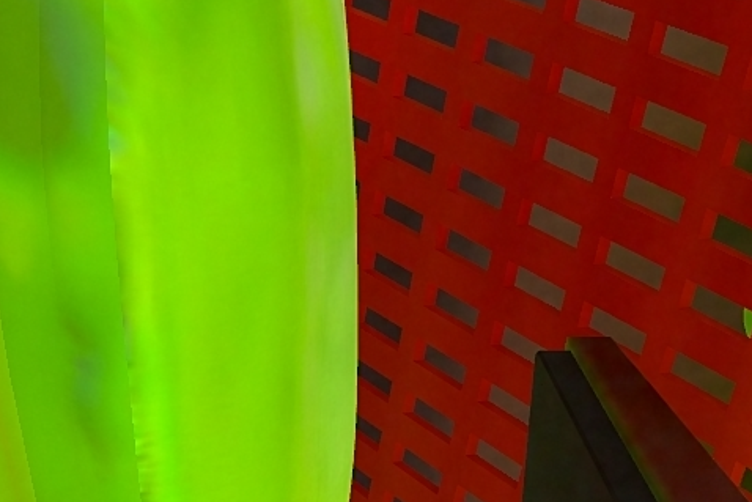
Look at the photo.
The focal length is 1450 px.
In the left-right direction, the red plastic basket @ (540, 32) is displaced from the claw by 36 mm right.
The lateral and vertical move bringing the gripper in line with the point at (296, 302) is 10 mm right and 7 mm up.
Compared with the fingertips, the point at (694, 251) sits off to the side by 50 mm right.
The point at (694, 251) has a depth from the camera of 144 mm.
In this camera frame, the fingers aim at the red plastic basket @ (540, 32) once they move up.
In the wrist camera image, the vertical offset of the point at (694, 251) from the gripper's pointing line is 15 mm up.
